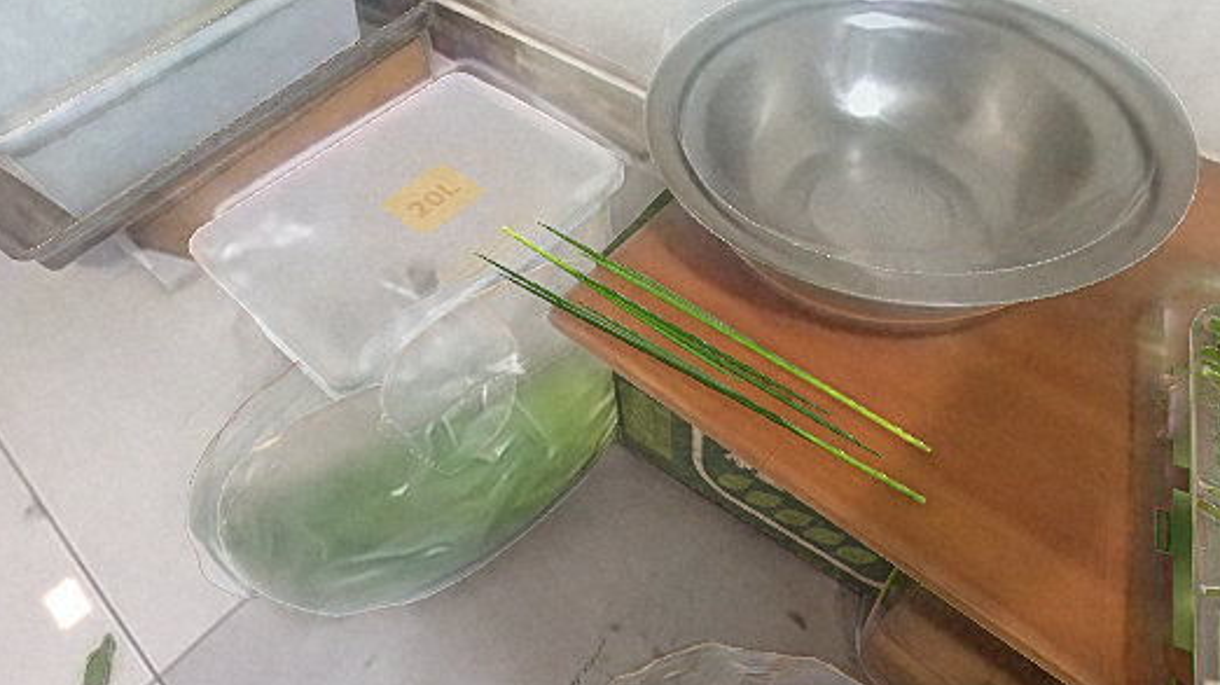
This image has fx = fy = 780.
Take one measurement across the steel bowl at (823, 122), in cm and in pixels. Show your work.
True size ≈ 33.2 cm
Opposite edges: (647, 148), (1198, 148)
Size in pixels = 1198 - 647 = 551 px
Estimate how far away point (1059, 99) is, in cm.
57.6
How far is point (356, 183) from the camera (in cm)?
89.1
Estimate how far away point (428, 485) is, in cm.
67.6
